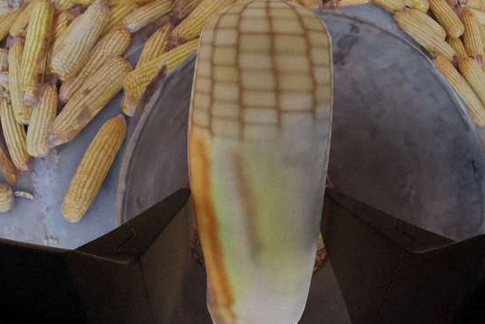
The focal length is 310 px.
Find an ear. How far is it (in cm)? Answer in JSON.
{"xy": [242, 222], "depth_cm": 8.7}
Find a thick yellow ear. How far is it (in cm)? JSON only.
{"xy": [471, 66], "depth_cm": 56.9}
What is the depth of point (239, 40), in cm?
7.6
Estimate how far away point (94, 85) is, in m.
0.50
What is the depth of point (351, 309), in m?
0.07
